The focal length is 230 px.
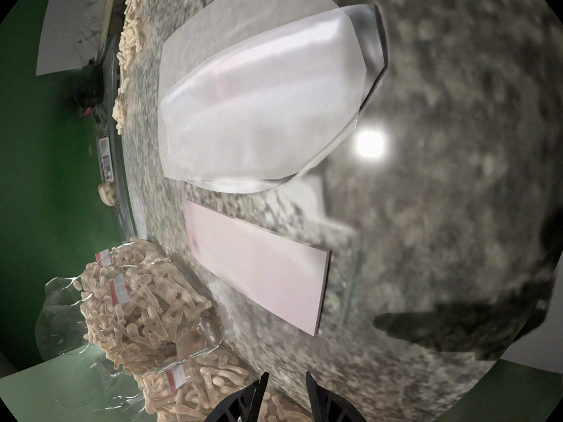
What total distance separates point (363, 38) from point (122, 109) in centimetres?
64.0

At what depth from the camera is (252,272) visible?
0.244 m

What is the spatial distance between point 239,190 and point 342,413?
0.196m

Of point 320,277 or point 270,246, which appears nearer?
point 320,277

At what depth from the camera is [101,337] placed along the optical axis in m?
0.229

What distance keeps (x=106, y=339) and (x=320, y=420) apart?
324 mm

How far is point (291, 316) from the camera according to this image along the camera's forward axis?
8.67 inches

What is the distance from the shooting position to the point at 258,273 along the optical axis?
23.7 cm

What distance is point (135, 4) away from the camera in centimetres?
33.2

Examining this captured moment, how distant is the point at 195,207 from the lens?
11.69 inches

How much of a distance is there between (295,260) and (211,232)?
13.4 centimetres

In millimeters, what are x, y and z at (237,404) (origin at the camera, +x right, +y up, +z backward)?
(-23, -101, -91)

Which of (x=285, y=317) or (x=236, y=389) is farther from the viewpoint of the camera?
(x=236, y=389)

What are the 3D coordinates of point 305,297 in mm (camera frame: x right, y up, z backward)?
(21, -77, -198)

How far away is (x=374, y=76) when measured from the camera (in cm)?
11.0

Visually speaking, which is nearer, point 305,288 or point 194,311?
point 305,288

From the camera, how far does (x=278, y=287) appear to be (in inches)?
8.66

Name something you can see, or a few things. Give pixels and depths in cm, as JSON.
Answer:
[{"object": "filled snack bag", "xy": [150, 312], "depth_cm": 30.0}]
